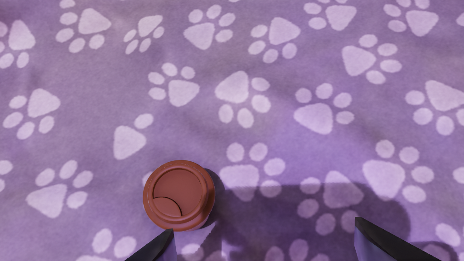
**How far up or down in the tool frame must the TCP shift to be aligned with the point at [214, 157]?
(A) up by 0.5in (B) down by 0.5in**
B

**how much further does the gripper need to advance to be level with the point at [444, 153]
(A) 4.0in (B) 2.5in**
A

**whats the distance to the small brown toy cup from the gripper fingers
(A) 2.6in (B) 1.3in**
A

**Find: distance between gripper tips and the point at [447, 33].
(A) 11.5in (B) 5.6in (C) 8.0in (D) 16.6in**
C

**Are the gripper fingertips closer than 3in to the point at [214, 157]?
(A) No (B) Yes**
A

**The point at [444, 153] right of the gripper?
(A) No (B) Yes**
B

